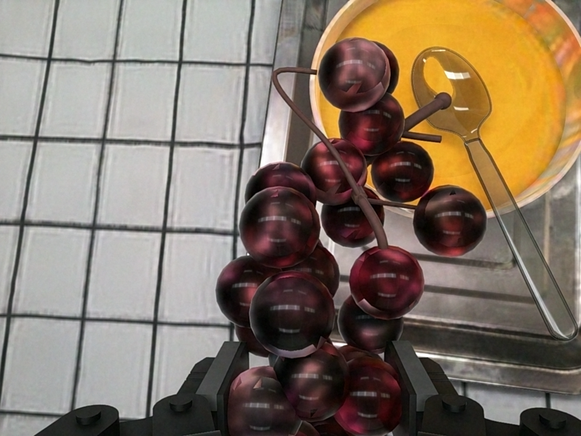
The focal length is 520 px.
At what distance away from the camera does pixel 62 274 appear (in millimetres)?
267

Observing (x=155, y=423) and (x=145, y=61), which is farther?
(x=145, y=61)

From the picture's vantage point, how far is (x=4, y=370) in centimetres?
26.0

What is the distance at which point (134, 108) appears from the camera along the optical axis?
0.284m

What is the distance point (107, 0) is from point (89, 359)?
201 millimetres

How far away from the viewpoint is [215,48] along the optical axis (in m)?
0.289

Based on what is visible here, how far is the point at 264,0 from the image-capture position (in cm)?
29.5

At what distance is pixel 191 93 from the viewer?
284mm

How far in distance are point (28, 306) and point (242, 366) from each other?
0.556ft

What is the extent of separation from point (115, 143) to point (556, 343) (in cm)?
24.5

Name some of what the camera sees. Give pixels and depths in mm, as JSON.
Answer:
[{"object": "clear grey spoon", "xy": [467, 115], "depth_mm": 224}]

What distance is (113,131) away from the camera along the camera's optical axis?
28.2 centimetres

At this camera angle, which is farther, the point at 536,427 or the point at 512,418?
the point at 512,418

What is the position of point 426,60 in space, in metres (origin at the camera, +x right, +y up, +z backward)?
(0.062, 0.071, -0.235)

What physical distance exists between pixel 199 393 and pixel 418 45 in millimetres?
185

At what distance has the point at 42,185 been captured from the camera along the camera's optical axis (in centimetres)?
27.7

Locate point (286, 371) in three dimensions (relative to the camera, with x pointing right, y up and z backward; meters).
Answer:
(-0.001, -0.037, -0.125)

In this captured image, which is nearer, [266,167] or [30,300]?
[266,167]
